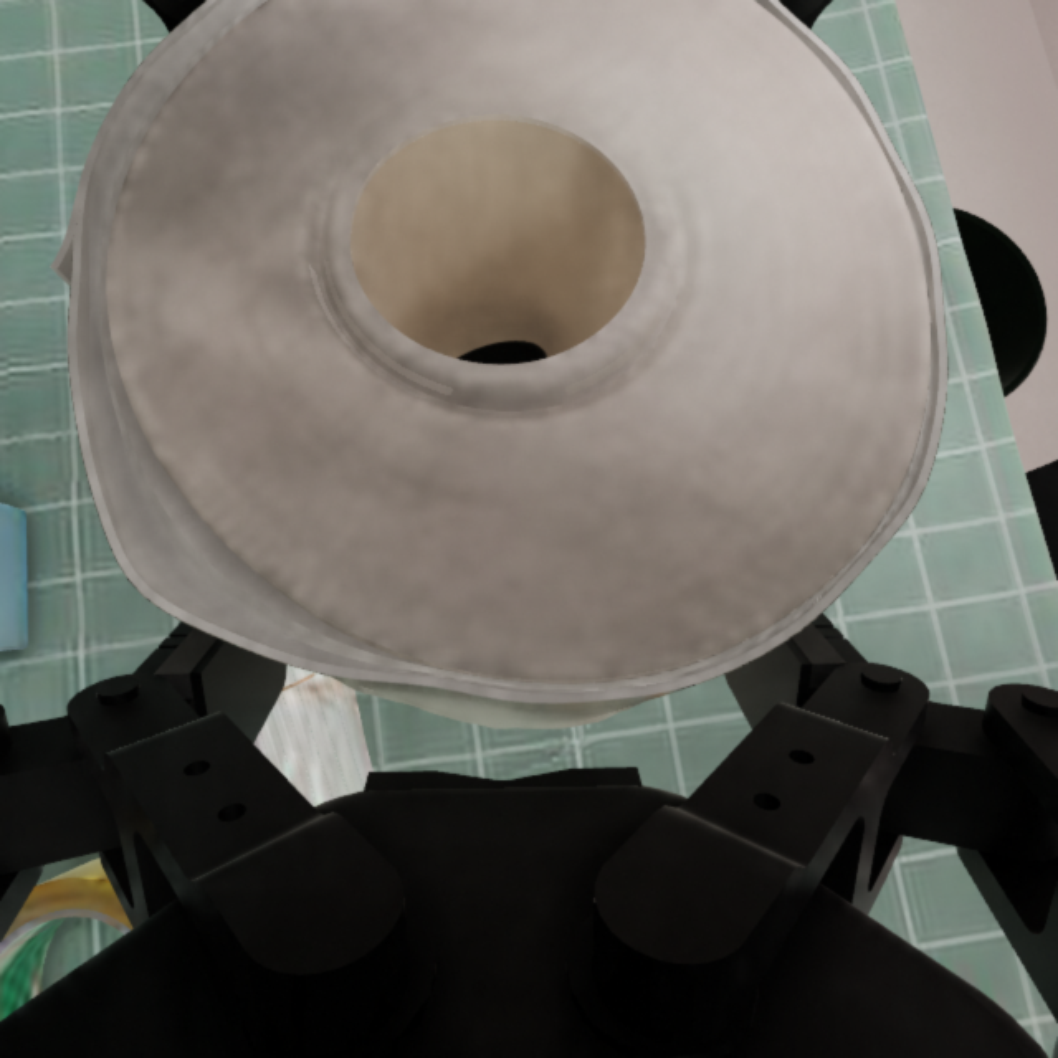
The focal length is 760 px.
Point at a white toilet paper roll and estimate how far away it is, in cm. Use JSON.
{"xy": [713, 134], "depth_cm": 11.2}
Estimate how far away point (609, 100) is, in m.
0.113
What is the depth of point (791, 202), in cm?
10.9
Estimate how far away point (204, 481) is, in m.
0.094
